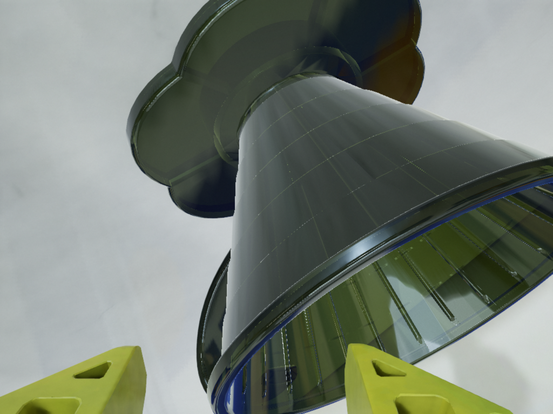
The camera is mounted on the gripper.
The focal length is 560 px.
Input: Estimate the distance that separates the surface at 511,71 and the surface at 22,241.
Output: 201 mm or so.
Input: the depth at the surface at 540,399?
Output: It's 398 mm away.
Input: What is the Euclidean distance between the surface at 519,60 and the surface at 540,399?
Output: Around 274 mm.
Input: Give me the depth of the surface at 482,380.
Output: The depth is 430 mm.
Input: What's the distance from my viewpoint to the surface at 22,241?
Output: About 186 mm from the camera.
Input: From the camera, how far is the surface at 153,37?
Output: Somewhere near 145 mm.
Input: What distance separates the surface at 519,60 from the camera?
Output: About 230 mm from the camera.
